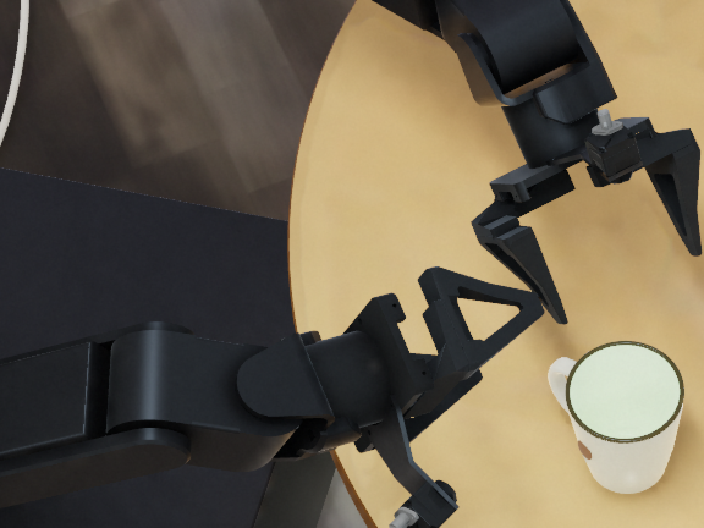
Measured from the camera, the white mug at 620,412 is 2.1 m away.
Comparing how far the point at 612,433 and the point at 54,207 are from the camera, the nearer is the point at 612,433.
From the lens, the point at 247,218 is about 2.8 m away.
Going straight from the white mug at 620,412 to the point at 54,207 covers 0.9 m.
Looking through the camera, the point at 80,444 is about 1.8 m away.
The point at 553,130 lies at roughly 2.0 m from the camera.
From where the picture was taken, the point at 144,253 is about 2.8 m away.
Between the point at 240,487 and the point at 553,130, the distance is 0.8 m.
